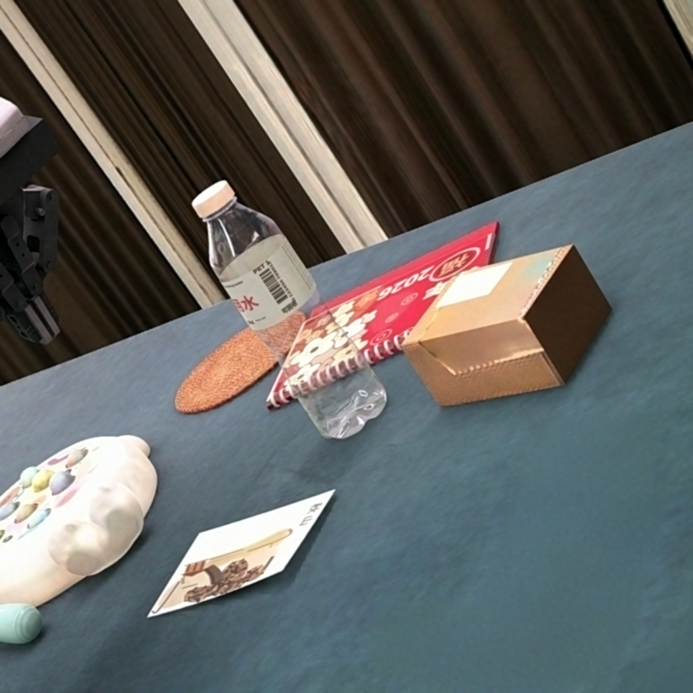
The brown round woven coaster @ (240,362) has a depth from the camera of 1325 mm.
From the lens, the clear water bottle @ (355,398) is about 1027 mm away.
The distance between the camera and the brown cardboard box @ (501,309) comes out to 922 mm.
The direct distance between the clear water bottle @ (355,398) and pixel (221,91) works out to 804 mm.
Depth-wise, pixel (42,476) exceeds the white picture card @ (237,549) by 218 mm.
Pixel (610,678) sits 640 mm from the camera.
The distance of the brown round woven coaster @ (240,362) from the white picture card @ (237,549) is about 369 mm.
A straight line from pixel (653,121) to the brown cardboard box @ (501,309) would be 918 mm long.
